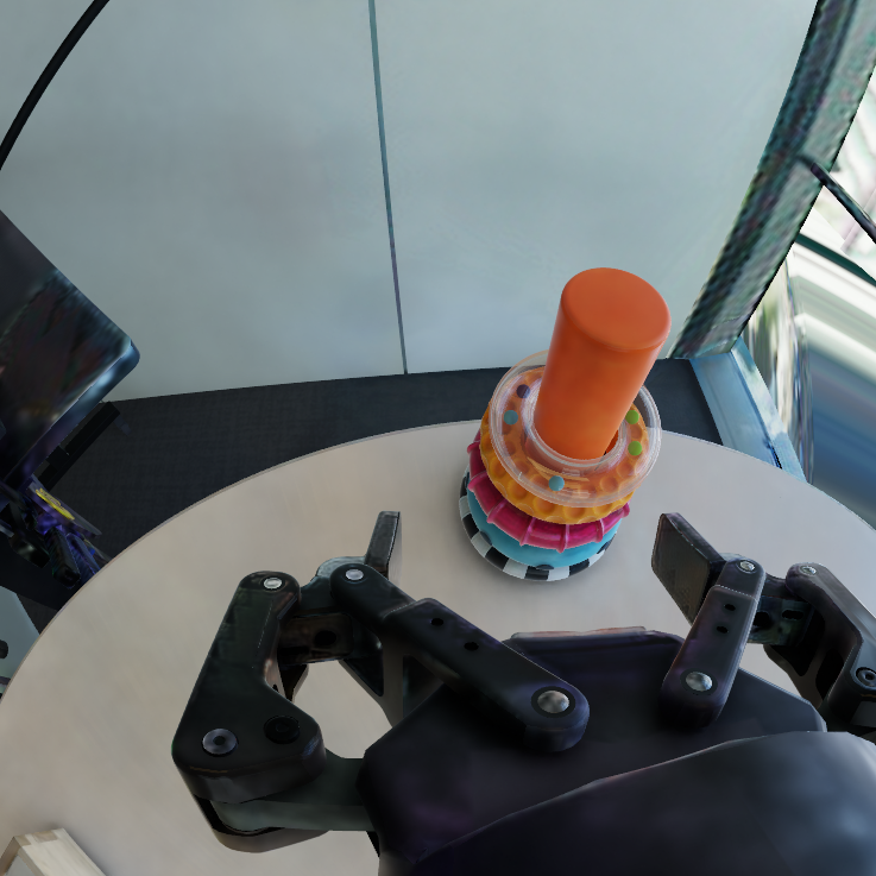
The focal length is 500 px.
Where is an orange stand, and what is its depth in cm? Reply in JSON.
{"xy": [609, 334], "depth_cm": 15.3}
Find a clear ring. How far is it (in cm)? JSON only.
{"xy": [511, 403], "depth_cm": 22.2}
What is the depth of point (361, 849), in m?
0.21
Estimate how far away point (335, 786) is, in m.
0.06
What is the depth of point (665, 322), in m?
0.16
